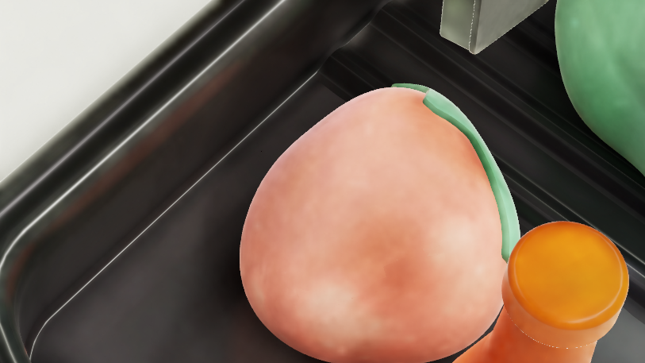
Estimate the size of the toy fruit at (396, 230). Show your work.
Actual size: about 5.3 cm
Edges: (261, 321), (496, 164)
Apparent size = sqrt((496 - 261)^2 + (321 - 164)^2) = 283 px
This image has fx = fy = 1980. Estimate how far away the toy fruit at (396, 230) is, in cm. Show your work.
Distance = focal length * actual size / apparent size = 1980 * 5.3 / 283 = 37.1 cm
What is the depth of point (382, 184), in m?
0.360
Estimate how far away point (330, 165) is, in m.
0.365
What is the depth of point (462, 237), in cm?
36.2
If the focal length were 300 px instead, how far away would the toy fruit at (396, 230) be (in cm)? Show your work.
Distance = focal length * actual size / apparent size = 300 * 5.3 / 283 = 5.6 cm
